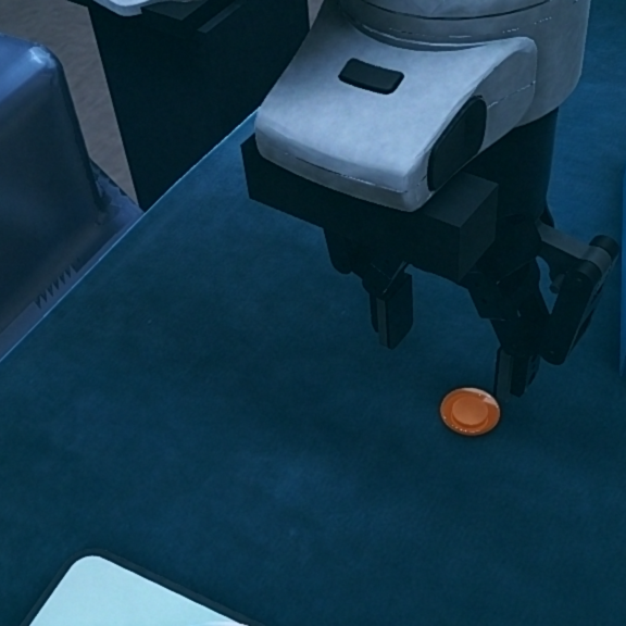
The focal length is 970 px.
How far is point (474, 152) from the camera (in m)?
0.322
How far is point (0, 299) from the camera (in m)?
0.788
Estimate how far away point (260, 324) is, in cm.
56.8
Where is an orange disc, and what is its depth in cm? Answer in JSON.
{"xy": [463, 410], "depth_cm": 50.0}
